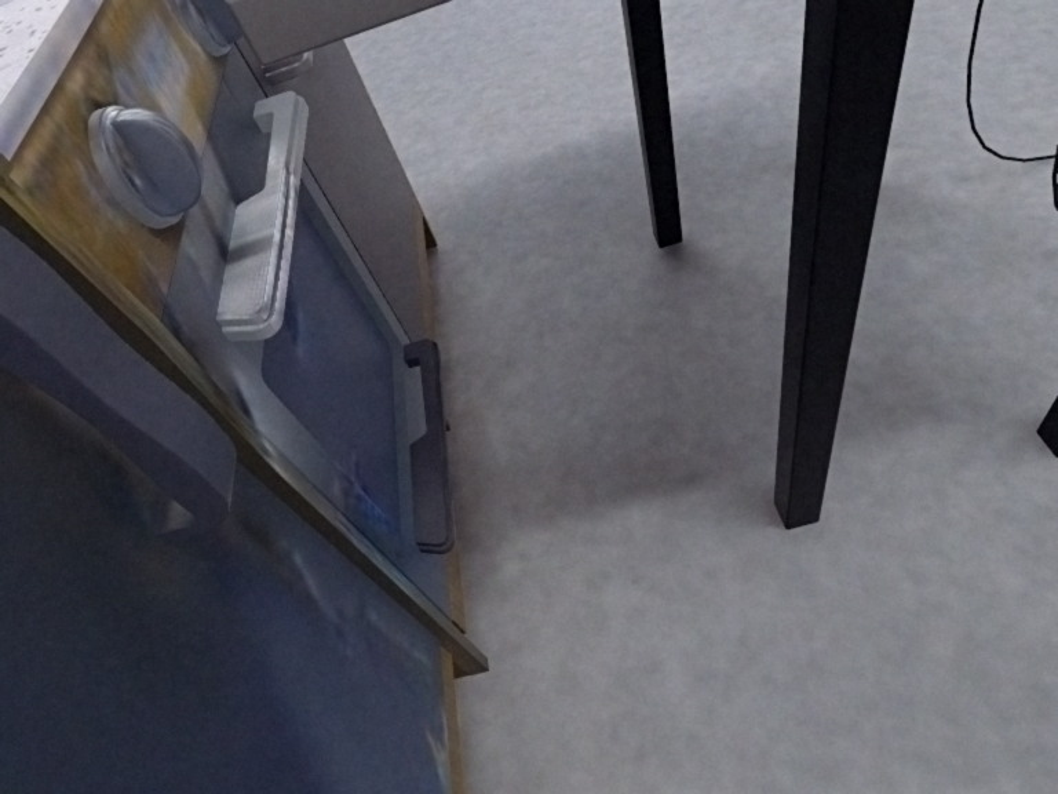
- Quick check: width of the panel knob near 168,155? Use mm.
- 36 mm
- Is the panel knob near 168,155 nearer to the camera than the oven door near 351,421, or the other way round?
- The panel knob
